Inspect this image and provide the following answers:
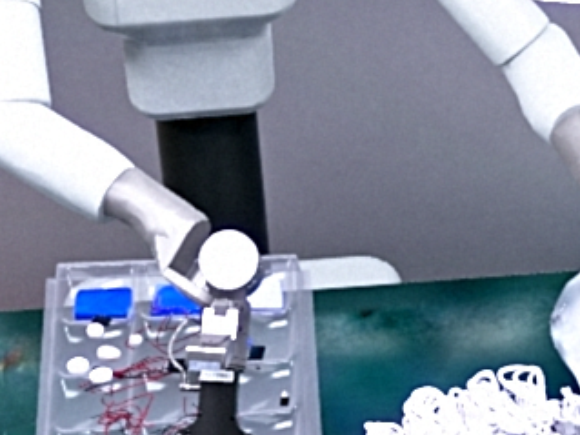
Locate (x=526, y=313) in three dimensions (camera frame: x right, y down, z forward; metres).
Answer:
(0.287, 0.117, 4.641)

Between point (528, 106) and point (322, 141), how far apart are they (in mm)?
1478

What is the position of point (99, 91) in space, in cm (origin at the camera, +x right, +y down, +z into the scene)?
(-30.4, -20.0, 608.0)

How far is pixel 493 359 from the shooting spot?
459.0cm

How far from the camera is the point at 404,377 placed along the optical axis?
15.018 feet

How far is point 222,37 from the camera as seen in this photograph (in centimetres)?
462.6

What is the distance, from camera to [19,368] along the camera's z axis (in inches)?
182.25

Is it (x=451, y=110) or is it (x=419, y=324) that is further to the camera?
(x=451, y=110)

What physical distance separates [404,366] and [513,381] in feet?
0.44

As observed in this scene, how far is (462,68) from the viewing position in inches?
238.74

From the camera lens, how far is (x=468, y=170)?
589.4 cm

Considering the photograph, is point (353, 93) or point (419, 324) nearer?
point (419, 324)

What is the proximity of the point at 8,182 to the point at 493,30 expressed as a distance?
156.1 cm

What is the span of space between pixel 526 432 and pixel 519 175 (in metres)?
1.51

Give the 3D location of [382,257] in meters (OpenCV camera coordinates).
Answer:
(0.140, 0.060, 5.768)

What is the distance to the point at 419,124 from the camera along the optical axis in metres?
5.98

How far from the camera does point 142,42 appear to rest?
15.185 feet

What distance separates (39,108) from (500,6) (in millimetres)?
564

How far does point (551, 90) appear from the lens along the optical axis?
4.47 metres

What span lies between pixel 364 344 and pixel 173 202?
389 millimetres
